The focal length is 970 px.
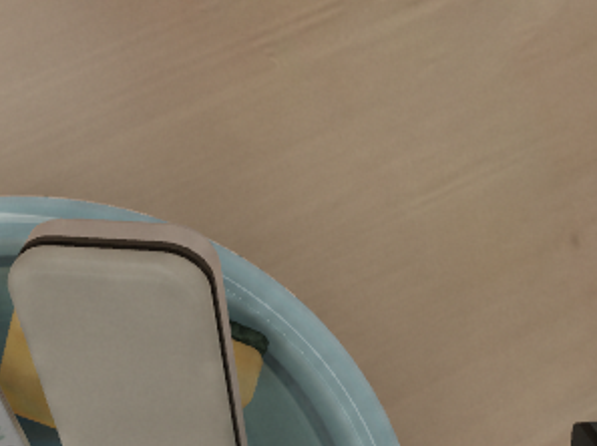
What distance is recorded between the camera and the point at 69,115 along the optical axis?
33.4 cm

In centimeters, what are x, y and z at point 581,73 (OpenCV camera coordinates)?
(10.8, -5.7, 36.5)

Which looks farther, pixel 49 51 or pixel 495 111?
pixel 495 111

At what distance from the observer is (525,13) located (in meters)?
0.362

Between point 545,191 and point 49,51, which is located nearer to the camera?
point 49,51

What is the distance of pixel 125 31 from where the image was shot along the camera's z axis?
337 mm

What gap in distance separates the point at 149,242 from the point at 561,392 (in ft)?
0.684

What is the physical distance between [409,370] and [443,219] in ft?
0.187

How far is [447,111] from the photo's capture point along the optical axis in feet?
1.169

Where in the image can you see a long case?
[167,394]

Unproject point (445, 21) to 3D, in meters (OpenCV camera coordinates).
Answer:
(0.054, -0.074, 0.356)

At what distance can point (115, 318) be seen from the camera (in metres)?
0.218

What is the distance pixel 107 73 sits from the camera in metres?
0.336

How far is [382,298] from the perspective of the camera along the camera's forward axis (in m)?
0.351

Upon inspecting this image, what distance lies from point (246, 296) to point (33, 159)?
10.9 centimetres

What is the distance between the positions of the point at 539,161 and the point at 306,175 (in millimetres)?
90

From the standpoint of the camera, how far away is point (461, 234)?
1.170 ft
